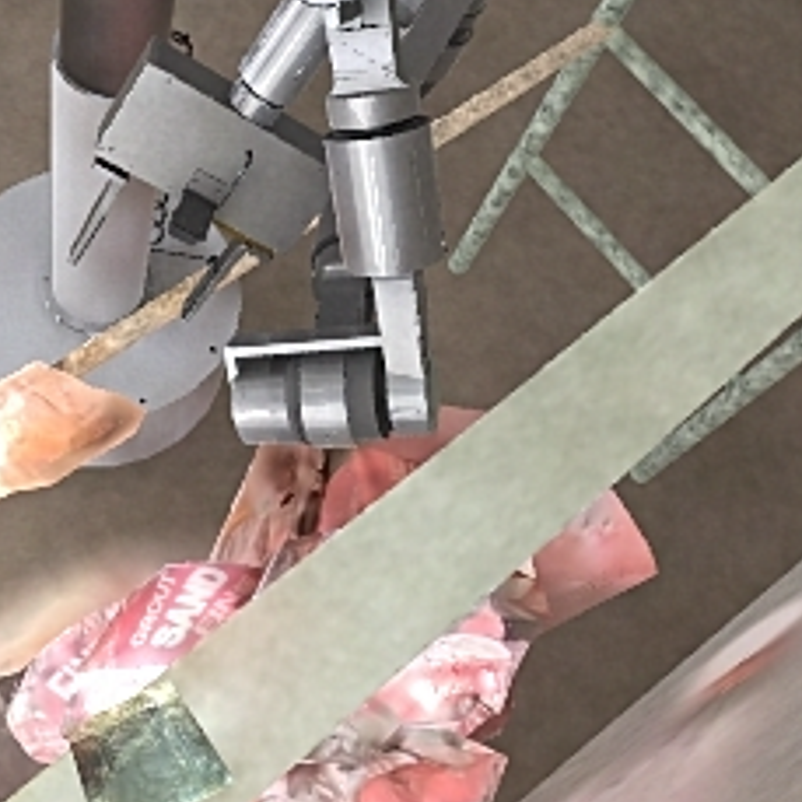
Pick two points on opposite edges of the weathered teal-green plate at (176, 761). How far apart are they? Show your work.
True size: about 9.3 cm
Edges: (84, 788), (203, 729)
Apparent size = sqrt((203 - 84)^2 + (788 - 729)^2) = 133 px
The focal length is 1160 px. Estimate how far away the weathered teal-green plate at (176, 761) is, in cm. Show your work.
Distance = focal length * true size / apparent size = 1160 * 9.3 / 133 = 81.1 cm
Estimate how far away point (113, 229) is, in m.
1.74
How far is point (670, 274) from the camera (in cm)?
108.1
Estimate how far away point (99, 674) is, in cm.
171.5
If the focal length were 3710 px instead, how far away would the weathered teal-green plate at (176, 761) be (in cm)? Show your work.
Distance = focal length * true size / apparent size = 3710 * 9.3 / 133 = 259.4 cm
